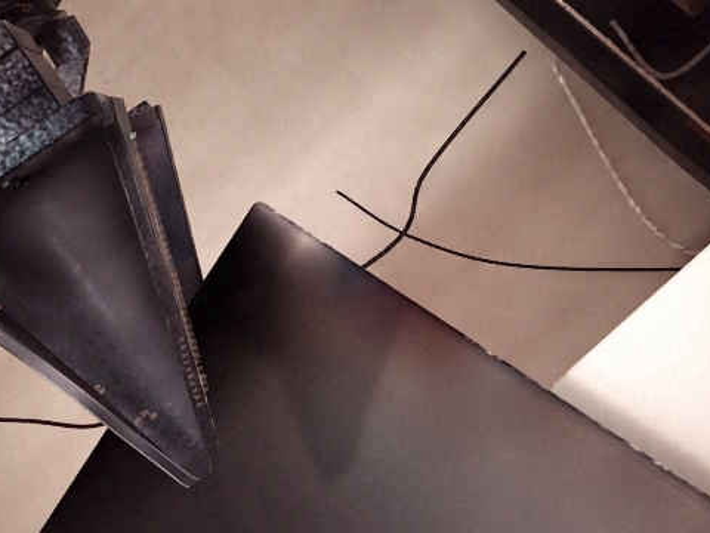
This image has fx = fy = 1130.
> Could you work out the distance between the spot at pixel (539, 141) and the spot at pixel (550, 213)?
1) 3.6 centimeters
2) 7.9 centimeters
2
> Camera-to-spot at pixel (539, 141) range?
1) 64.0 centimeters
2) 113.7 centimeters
2
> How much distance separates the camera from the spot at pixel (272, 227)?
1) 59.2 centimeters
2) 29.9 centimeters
2
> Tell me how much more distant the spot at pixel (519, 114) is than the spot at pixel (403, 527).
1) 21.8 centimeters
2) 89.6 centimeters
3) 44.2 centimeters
2
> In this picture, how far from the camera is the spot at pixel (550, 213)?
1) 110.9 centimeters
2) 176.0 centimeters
1
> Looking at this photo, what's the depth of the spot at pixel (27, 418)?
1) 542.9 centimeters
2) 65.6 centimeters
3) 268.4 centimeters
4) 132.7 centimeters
4
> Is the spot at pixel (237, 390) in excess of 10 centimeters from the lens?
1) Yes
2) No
1
